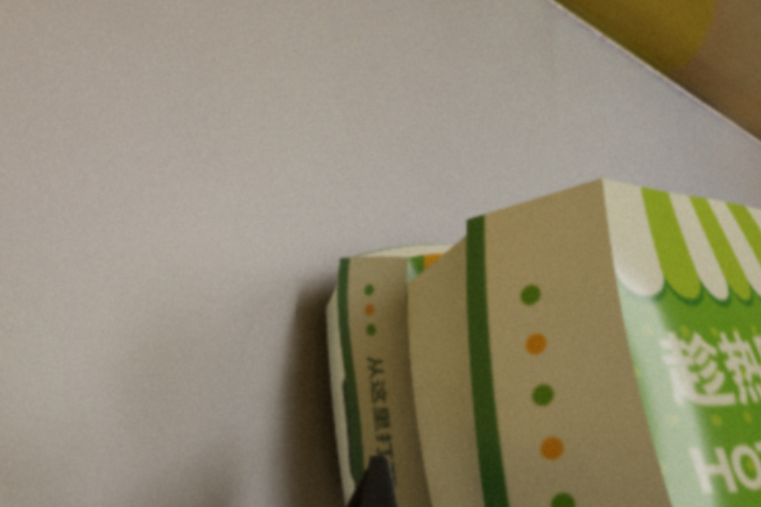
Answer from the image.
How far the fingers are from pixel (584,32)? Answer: 41.2 centimetres.
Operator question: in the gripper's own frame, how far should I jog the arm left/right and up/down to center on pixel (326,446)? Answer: Left: 2.8 centimetres; down: 7.0 centimetres.
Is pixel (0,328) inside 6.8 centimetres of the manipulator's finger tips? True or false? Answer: False.
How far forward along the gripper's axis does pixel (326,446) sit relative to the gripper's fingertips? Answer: 7.3 centimetres.
